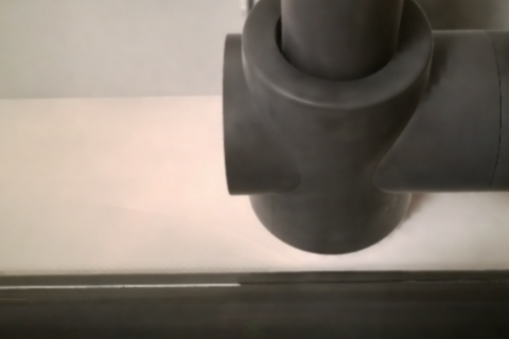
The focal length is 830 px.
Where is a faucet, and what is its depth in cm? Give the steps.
Location: (383, 137)
Opposite edges: (222, 119), (500, 119)
Size in pixels = 500 − 222 = 278 px
Actual size ≈ 5.0 cm
Distance from the camera = focal length × actual size / size in pixels = 830 × 5.0 / 278 = 14.9 cm
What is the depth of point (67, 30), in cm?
18.5
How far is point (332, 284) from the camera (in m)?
0.165
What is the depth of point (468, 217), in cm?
18.1
